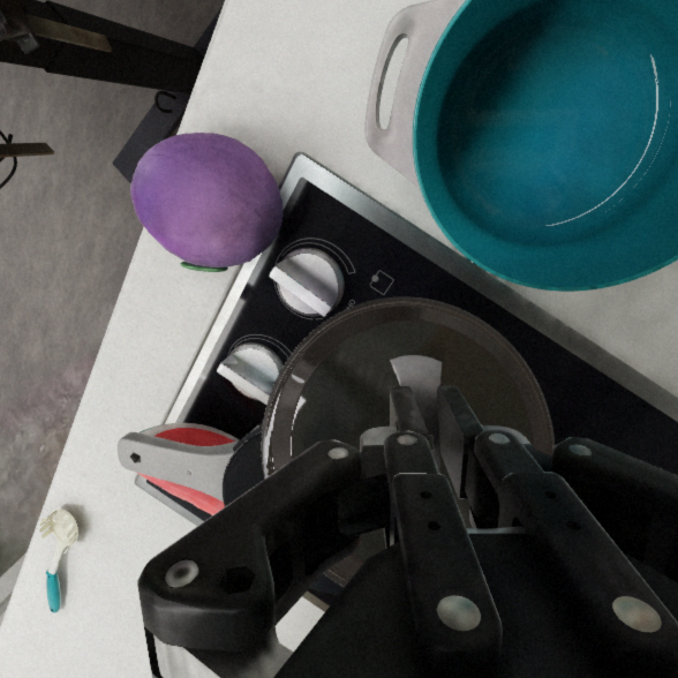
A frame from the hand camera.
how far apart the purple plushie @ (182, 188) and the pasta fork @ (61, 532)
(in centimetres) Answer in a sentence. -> The distance of the purple plushie @ (182, 188) from the pasta fork @ (61, 532) is about 39.0 centimeters.
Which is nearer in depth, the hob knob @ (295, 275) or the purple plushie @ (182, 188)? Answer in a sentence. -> Of the hob knob @ (295, 275) and the purple plushie @ (182, 188), the camera is closer to the purple plushie.
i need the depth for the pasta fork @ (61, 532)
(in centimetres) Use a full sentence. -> The camera's distance to the pasta fork @ (61, 532) comes out to 45.1 centimeters.
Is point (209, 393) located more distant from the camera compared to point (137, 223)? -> no
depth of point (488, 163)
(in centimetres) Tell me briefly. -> The picture puts point (488, 163) at a depth of 24.0 centimeters.
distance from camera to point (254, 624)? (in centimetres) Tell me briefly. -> Point (254, 624) is at a depth of 7.6 centimeters.
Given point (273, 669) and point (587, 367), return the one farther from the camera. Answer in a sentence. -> Out of point (273, 669) and point (587, 367), the one further from the camera is point (587, 367).
